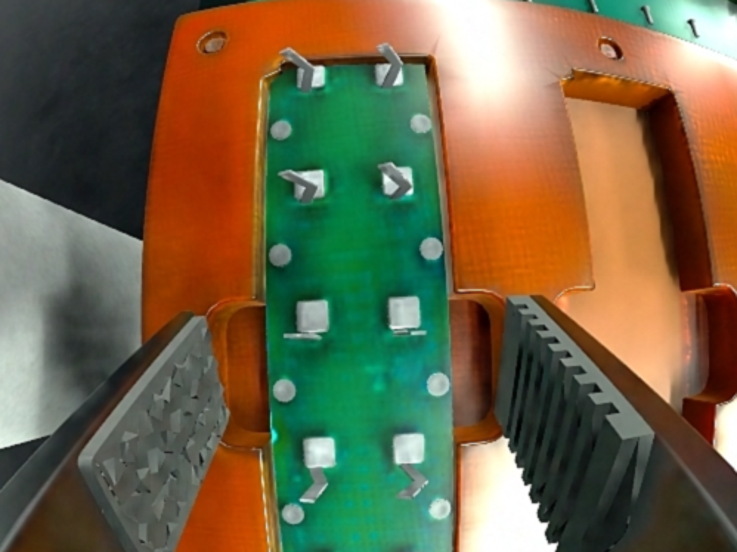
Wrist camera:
When the point at 86,64 and the point at 307,158 are compared by distance to the camera, the closer is the point at 307,158.
The direct distance between the point at 307,158 and the green circuit board near 364,257 works out to 1.2 in.
As far as I can tell, the green circuit board near 364,257 is 4.0 in from the camera.
Seen from the camera, the point at 172,253 lies at a depth of 3.9 in.
Relative to the camera, the point at 259,543 sits at a depth of 3.5 in.
The camera sees the point at 365,300 at a depth of 3.9 in.
As far as I can tell, the point at 526,517 is 3.5 in from the camera.
